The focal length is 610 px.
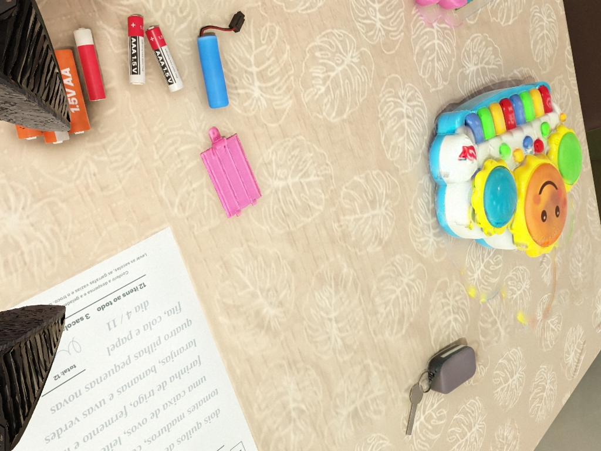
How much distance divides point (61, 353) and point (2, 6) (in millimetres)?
292

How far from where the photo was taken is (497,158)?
0.636 meters

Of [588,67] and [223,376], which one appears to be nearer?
[223,376]

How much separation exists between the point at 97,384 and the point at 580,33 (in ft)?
3.124

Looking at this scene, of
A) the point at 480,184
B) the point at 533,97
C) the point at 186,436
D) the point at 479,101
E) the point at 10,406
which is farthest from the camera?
the point at 533,97

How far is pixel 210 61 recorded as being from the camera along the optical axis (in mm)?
431

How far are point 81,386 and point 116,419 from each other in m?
0.036

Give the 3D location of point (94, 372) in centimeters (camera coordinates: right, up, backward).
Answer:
(-13.5, -9.6, -39.7)

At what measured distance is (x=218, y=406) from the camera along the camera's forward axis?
463mm

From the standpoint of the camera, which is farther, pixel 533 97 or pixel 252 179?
pixel 533 97

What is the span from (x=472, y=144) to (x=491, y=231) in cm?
9.1

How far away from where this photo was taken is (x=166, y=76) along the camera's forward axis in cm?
41.6

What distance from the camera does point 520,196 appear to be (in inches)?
25.37

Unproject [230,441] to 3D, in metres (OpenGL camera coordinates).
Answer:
(-0.054, -0.168, -0.472)

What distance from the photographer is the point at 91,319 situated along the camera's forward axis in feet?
1.294

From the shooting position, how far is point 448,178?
24.35 inches

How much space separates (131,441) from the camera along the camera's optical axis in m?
0.418
